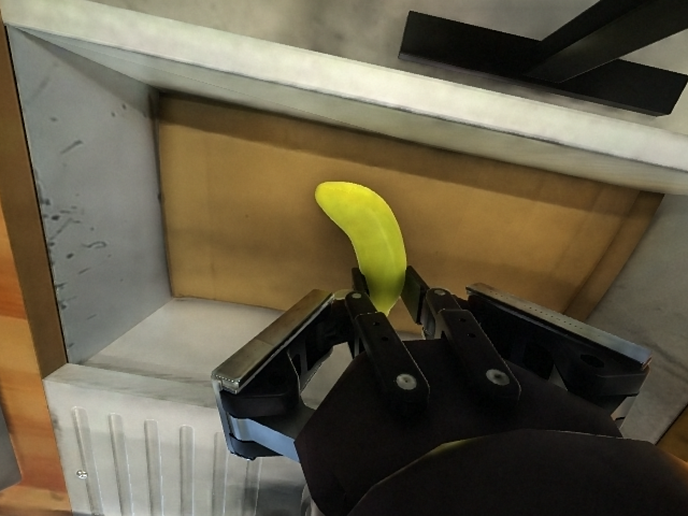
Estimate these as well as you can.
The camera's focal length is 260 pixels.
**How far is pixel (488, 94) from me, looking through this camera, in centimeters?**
The depth is 9.3 centimeters.

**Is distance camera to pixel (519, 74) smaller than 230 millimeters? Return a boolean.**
False

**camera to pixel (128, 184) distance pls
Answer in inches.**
It's roughly 5.9 inches from the lens.

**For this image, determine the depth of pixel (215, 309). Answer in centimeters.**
Estimated at 21.2 centimeters.

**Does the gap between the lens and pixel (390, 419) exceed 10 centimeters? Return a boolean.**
False

